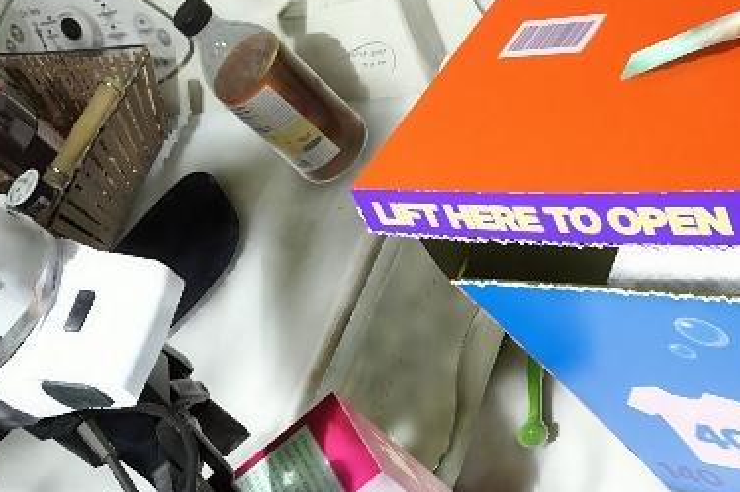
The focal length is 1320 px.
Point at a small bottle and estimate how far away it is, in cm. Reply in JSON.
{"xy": [277, 111], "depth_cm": 103.5}
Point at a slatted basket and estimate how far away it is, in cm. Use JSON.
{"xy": [143, 131], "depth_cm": 126.4}
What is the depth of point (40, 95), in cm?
146.1
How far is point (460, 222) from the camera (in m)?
0.52
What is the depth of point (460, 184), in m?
0.51
